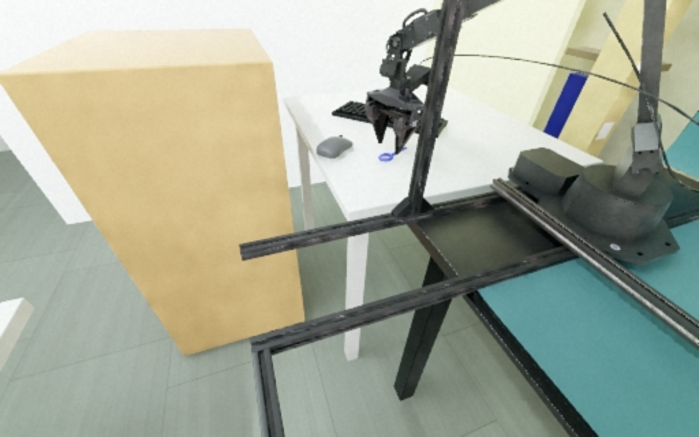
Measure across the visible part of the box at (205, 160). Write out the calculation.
True size ≈ 50.5 cm
Endpoints: (99, 231), (278, 112)
Size in the image = sqrt((278 - 99)^2 + (231 - 112)^2) = 215 px
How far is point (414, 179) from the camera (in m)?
0.51
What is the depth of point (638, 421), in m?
0.31
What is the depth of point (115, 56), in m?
0.60
